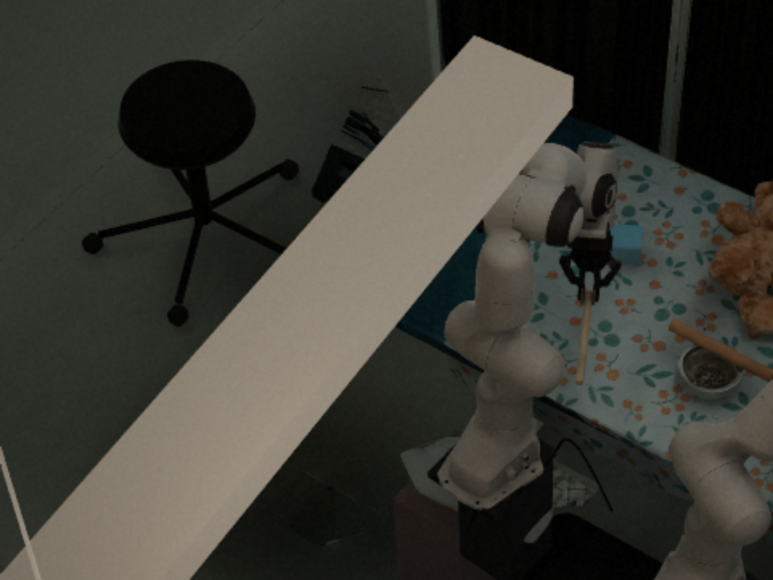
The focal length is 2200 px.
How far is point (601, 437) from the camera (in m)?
4.543
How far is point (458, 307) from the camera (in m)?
4.200
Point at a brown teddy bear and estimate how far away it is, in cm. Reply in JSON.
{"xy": [760, 232], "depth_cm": 471.5}
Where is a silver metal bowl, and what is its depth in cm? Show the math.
Position in the image: (701, 359)
Opposite edges: (678, 361), (733, 388)
Span in pixels = sqrt((733 - 678)**2 + (388 - 361)**2) = 61 px
True span ~ 12.8 cm
Distance from the camera = focal length * true span / span in pixels = 2200 * 12.8 / 61 = 461.6 cm
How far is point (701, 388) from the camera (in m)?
4.478
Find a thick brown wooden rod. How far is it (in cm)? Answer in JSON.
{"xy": [740, 360], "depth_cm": 449.6}
